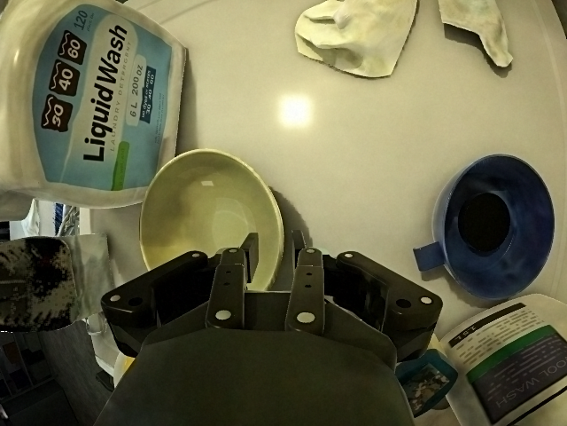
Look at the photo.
Prompt: Estimate the distance from the camera to the black lid at (477, 232). Give it in m. Number only.
Response: 0.174

Prompt: distance from camera to the off-white cloth at (470, 19) (m)? Number only.
Response: 0.157

Prompt: the depth at the blue cup at (522, 269) (m)? Number only.
Response: 0.148

Prompt: distance camera the crumpled white cloth at (352, 36)
Give it in m. Number only.
Response: 0.177

